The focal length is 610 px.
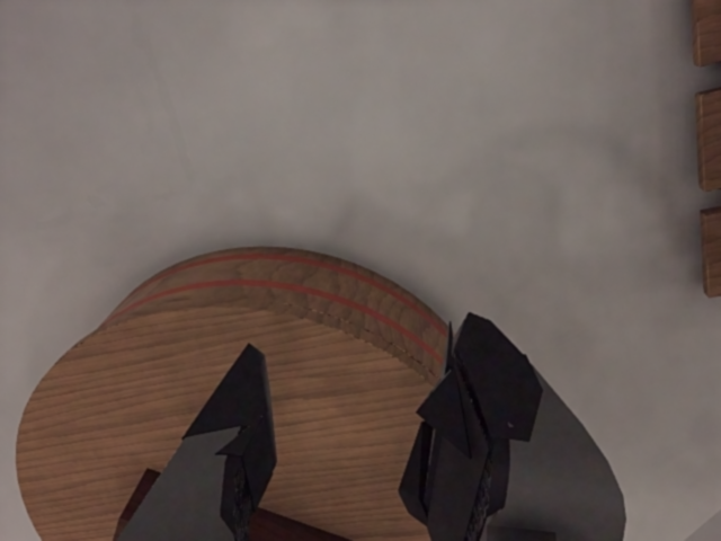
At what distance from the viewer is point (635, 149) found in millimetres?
195

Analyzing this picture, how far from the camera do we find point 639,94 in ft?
0.61

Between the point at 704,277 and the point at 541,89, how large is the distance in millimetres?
85

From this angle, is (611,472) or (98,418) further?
(98,418)

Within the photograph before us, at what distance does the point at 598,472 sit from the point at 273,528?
0.499 feet

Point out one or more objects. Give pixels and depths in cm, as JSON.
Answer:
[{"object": "tub", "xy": [386, 301], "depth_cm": 20.8}]

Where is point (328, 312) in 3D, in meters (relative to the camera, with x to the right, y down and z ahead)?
(-0.010, 0.013, 0.187)

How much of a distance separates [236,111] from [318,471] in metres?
0.12

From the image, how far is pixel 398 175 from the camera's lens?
206mm

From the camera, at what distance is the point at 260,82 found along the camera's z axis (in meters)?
0.20

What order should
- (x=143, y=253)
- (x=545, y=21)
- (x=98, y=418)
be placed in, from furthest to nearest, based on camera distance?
(x=143, y=253), (x=98, y=418), (x=545, y=21)

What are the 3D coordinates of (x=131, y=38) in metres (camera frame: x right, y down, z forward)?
(-0.073, -0.074, 0.195)

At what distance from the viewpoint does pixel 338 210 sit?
21.4 centimetres

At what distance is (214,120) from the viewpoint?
0.669 ft

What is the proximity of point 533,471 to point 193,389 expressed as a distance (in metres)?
0.13

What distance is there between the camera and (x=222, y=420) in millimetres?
111

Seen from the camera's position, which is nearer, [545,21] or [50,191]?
[545,21]

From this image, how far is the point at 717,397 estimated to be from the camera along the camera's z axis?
0.23 metres
